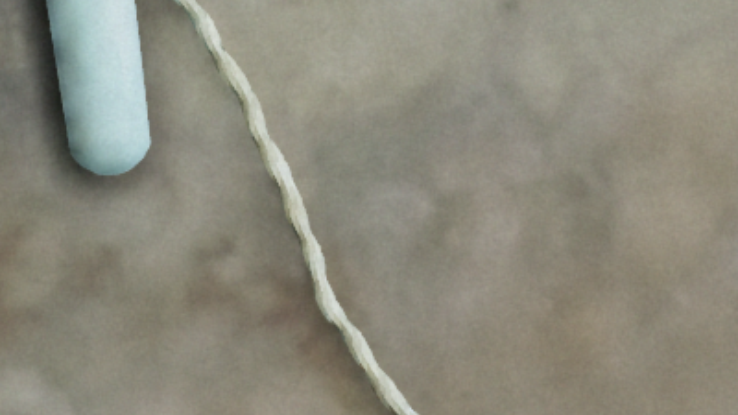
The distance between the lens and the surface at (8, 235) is 39.8 cm.
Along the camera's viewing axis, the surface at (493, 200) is 40.0 cm out.
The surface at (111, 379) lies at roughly 39.2 cm from the camera.
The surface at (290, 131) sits 40.3 cm from the camera.
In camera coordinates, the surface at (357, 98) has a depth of 40.4 cm.
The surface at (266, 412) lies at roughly 39.0 cm from the camera.
